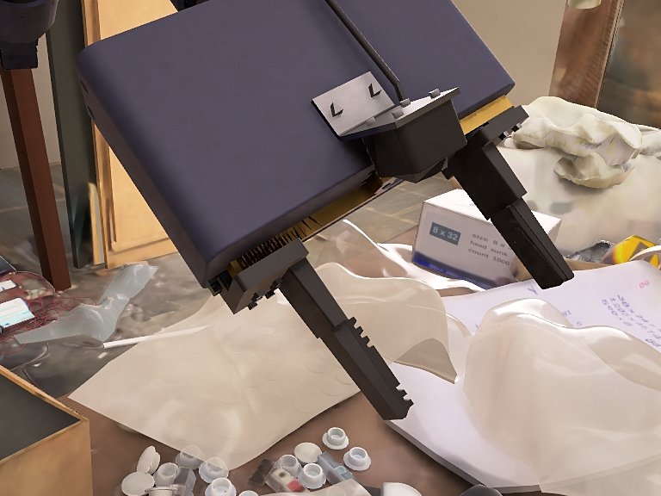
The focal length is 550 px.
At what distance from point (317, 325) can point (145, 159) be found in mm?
81

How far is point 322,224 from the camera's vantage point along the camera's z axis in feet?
0.672

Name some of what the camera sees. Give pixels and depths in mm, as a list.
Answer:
- clear wrapper [121,288]: 1926 mm
- brown post [29,155]: 1719 mm

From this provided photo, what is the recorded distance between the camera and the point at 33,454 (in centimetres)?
19.5

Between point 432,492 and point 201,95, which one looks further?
point 432,492

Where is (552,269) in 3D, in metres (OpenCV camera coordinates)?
(0.089, 0.008, 0.222)

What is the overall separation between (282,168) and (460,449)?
0.209 m

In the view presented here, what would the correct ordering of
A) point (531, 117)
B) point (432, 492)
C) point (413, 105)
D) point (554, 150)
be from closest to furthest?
point (413, 105)
point (432, 492)
point (554, 150)
point (531, 117)

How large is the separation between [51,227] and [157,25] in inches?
73.74

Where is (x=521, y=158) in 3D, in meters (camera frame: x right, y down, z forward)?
(0.219, -0.102, 0.635)

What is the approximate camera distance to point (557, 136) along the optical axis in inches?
24.53

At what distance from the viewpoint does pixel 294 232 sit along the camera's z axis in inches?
7.93

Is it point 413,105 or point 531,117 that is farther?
point 531,117

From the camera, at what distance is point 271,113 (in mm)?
192

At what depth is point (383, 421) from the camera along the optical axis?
34.9 centimetres

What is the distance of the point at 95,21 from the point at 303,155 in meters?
1.881

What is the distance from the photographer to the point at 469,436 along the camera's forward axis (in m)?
0.325

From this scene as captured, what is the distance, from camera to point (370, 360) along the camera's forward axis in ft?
0.622
